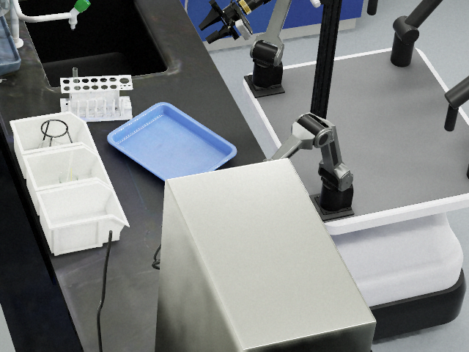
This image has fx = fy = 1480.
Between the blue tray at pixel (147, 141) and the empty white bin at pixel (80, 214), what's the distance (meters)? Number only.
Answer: 0.39
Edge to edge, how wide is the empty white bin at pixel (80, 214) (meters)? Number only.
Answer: 0.24
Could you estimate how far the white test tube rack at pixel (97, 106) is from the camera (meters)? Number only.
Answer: 4.69
